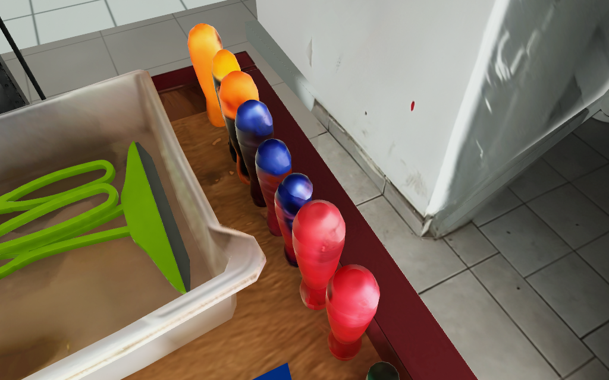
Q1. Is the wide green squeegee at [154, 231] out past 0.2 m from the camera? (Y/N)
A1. Y

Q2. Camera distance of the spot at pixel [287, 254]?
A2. ~0.338 m

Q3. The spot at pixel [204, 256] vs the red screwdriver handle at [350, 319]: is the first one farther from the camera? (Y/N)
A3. Y

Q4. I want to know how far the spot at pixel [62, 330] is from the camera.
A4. ~0.315 m

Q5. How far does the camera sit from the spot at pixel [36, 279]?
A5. ~0.341 m

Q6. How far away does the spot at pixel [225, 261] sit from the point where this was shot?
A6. ~0.281 m

